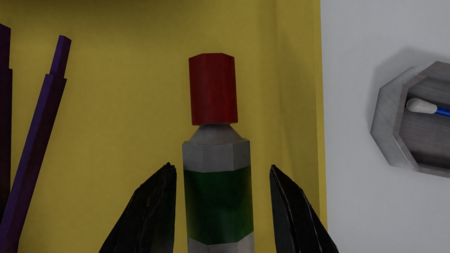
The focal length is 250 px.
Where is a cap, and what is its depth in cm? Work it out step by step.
Position in the image: (212, 109)
Opposite edges: (211, 53), (214, 123)
Size in the image = sqrt((214 - 211)**2 + (123 - 53)**2) = 70 px
True size ~ 3.2 cm
Depth = focal length * true size / size in the image = 250 * 3.2 / 70 = 11.4 cm
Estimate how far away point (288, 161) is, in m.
0.134
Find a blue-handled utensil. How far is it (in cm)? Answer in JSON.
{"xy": [429, 108], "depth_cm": 14.3}
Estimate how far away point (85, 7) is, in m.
0.132
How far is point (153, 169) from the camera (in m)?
0.138
